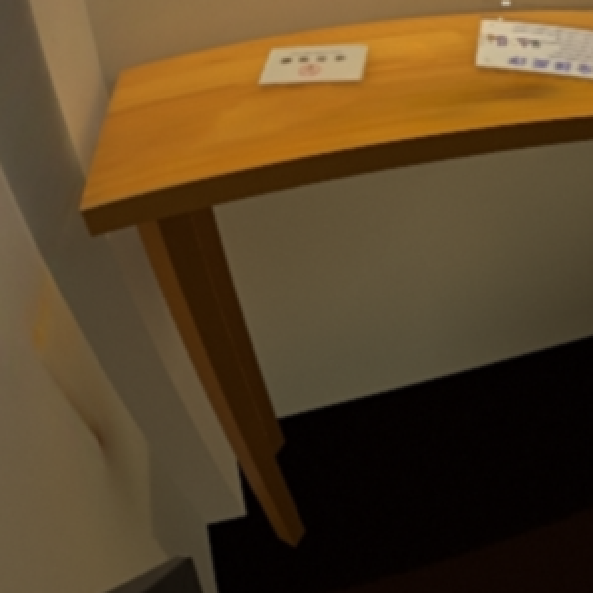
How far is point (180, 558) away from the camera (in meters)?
0.10

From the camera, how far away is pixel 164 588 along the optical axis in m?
0.09

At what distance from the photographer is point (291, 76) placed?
1.759 feet

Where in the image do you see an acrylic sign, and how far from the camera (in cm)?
[524, 36], 53.7 cm

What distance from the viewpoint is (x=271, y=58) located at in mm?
562

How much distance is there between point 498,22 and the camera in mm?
558
